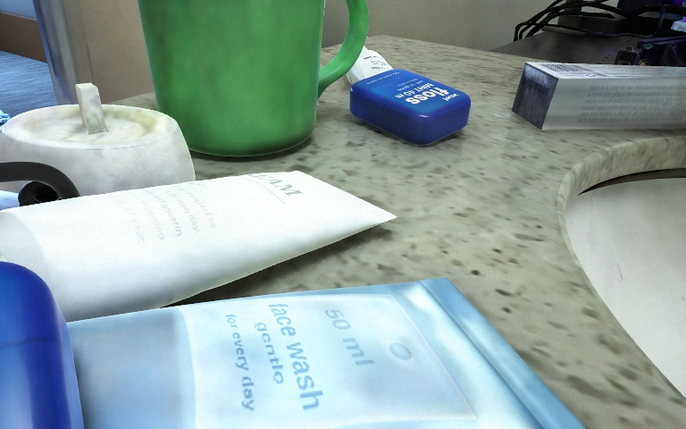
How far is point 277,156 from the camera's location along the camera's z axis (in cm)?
20.4

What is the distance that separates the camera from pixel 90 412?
2.61 inches

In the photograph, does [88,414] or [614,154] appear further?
[614,154]

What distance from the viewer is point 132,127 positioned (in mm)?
161

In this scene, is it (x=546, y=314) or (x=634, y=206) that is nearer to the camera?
(x=546, y=314)

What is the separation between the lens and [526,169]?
0.687ft

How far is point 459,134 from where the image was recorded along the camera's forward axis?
0.797 ft

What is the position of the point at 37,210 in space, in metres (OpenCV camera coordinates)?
(-0.060, -0.001, 0.095)

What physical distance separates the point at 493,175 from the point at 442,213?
4.5 centimetres

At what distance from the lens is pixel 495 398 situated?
0.089 metres

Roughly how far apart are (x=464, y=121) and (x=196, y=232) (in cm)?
16.5

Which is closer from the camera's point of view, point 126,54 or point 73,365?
point 73,365

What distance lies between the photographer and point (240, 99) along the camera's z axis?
0.597ft

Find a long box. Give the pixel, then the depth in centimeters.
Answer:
(601, 88), 24.9 centimeters

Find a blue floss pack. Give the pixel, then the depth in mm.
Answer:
(405, 95), 231 mm

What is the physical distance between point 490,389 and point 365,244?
0.066 metres

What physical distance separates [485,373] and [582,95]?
0.665 ft

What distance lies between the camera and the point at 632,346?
117mm

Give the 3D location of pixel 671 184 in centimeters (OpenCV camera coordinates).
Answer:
(19.5, -1.8, 28.5)
